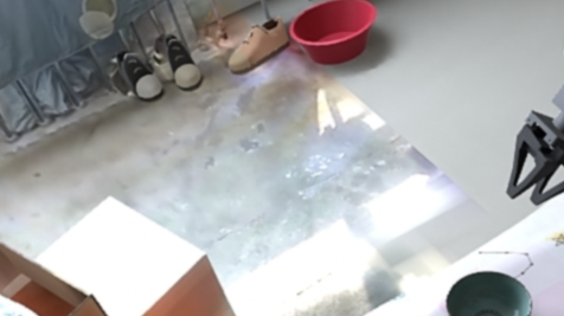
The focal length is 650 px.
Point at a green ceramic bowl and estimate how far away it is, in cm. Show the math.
Position in the image: (484, 315)
Endpoints: (446, 308), (532, 308)
Apparent size = 532 - 446 = 86 px
Physical size: about 11.0 cm
Distance from the camera = focal length * physical size / apparent size = 650 * 11.0 / 86 = 83.1 cm
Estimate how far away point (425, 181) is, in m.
1.82
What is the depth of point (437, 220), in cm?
170.9
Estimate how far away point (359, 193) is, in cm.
185.4
